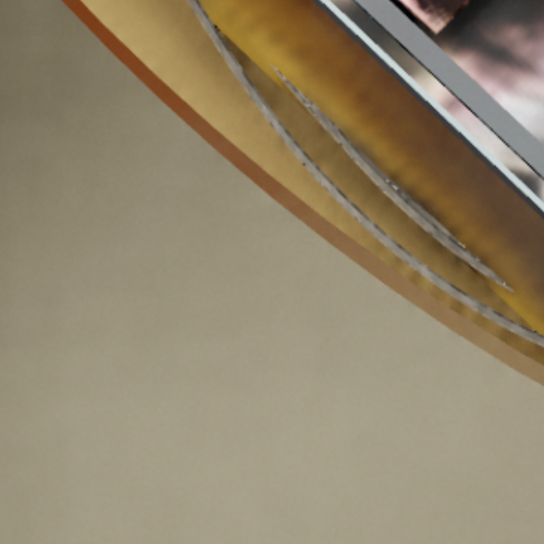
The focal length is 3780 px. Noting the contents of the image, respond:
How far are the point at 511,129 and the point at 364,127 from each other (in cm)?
6.6

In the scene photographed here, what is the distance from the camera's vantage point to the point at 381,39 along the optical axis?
740 millimetres

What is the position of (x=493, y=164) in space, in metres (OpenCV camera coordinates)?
(0.038, -0.018, 0.643)

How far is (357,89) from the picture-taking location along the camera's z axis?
2.232 feet

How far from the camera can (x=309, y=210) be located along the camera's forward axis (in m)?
0.742

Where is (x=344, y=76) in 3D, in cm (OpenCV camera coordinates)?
(1.3, -3.5, 68.0)

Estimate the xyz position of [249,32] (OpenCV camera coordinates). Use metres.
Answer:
(-0.004, -0.046, 0.722)

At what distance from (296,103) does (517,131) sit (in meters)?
0.106

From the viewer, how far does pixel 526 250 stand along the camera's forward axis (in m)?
0.675

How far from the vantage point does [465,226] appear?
704mm

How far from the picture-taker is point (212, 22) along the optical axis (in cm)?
73.3

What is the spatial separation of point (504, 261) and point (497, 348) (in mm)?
46

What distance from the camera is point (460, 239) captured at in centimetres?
71.9

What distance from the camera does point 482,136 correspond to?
736mm

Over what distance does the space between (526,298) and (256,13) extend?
74 millimetres

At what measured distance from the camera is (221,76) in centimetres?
74.3
